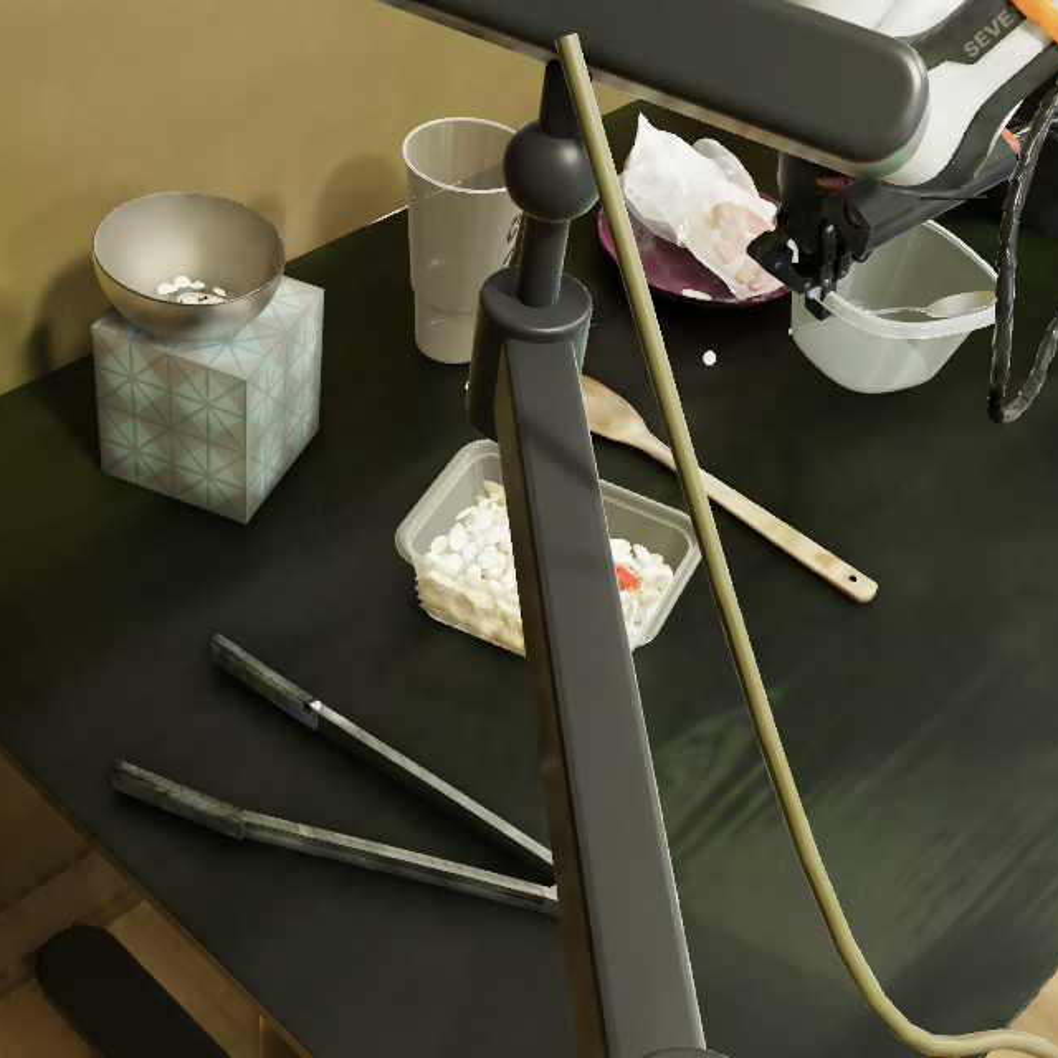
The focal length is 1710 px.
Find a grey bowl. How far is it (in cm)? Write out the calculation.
Position in the image: (189, 243)
Edges: (94, 266), (284, 266)
Size in the image = 284 - 94 = 190 px
Actual size ~ 12.5 cm
Distance = focal length * actual size / size in the image = 1710 * 12.5 / 190 = 112.5 cm
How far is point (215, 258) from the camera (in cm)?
116.6
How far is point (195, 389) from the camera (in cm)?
111.7
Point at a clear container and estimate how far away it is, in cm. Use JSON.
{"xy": [462, 495], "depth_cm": 116.7}
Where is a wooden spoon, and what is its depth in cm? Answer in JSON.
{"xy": [748, 514], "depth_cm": 124.2}
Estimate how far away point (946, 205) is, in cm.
111.9
